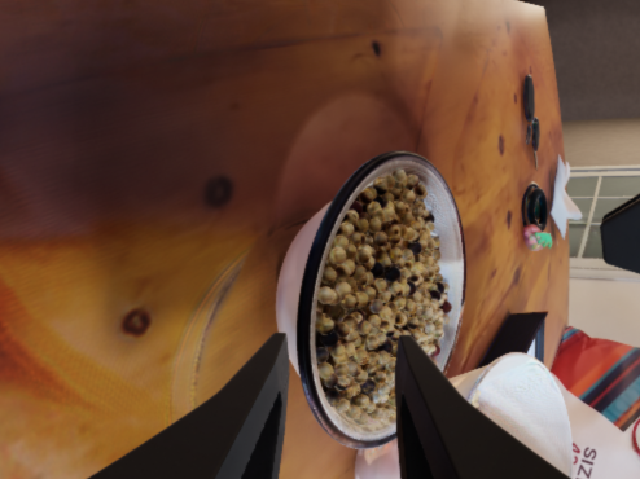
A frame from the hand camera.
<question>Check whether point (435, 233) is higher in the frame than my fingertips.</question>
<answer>Yes.</answer>
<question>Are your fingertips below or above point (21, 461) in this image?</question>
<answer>The fingertips appear above point (21, 461) in the image.</answer>
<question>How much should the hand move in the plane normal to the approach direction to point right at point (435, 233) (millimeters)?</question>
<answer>Move 43 mm right and 23 mm down.</answer>
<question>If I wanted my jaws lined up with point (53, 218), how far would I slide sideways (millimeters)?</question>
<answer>About 79 mm left.</answer>
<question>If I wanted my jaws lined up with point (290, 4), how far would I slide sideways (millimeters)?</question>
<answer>About 24 mm left.</answer>
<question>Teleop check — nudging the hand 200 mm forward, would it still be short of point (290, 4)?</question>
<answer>No.</answer>
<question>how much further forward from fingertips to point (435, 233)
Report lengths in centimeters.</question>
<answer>Approximately 10.1 cm.</answer>
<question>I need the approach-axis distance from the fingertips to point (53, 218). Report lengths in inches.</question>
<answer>Roughly 0.4 in ahead of the tips.</answer>
